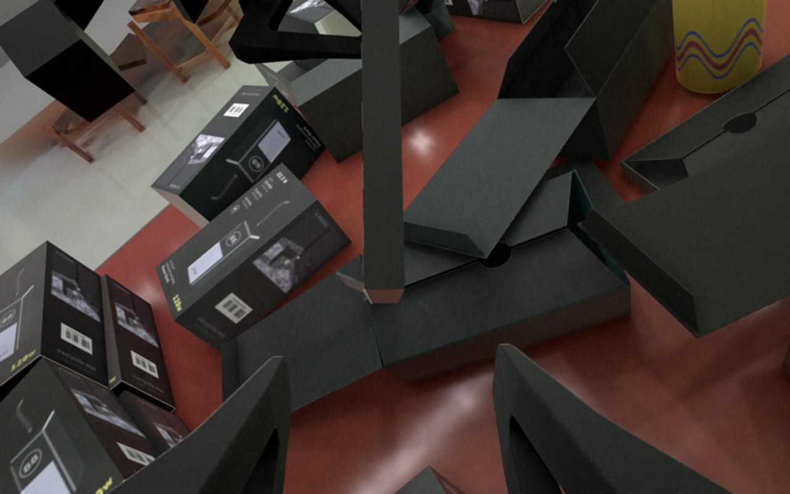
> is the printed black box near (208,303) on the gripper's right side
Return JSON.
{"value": false}
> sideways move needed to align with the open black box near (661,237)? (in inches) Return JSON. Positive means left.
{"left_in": -6.0}
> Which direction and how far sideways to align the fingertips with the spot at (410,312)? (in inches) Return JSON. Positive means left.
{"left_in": -0.7}
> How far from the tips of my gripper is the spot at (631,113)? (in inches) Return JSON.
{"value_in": 17.3}
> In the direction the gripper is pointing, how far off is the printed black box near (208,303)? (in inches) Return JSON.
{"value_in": 13.1}
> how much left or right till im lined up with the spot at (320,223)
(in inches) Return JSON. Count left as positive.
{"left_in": 2.5}
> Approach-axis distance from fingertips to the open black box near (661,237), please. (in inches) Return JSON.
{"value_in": 6.5}
